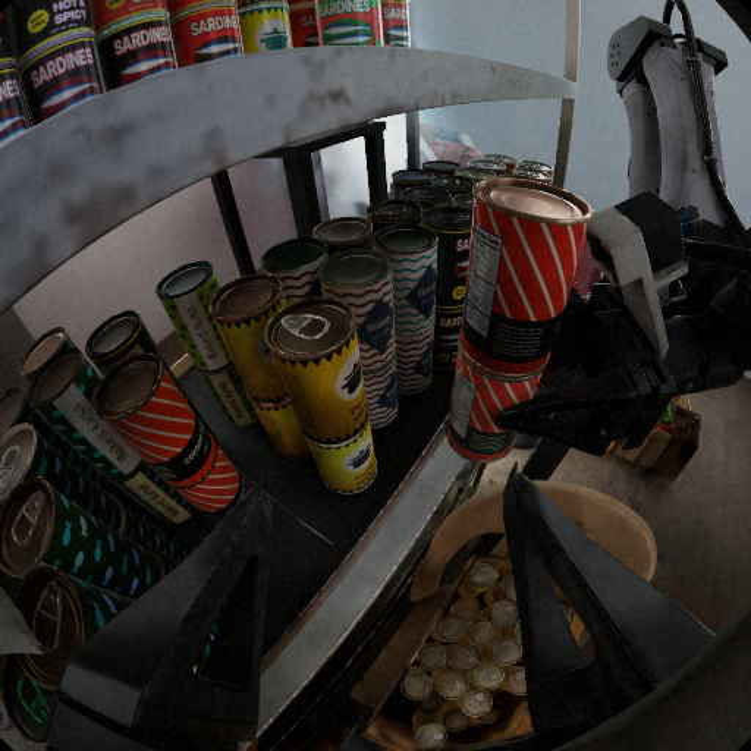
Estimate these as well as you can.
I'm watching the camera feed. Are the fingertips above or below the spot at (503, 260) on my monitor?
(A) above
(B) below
(B) below
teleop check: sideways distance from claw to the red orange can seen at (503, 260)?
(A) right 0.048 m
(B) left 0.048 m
(A) right 0.048 m
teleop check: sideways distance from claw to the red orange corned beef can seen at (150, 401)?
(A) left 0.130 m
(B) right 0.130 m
(A) left 0.130 m
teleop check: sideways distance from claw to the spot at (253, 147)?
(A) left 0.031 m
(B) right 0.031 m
(A) left 0.031 m
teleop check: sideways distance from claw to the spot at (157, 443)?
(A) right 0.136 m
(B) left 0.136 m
(B) left 0.136 m
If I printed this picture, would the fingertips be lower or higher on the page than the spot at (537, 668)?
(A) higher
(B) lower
(A) higher
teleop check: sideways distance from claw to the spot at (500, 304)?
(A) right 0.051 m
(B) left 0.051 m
(A) right 0.051 m
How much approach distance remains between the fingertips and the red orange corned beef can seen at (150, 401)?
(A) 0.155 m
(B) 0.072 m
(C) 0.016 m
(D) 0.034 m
(B) 0.072 m
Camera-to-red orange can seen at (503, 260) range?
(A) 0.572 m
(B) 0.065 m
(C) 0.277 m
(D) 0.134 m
(D) 0.134 m
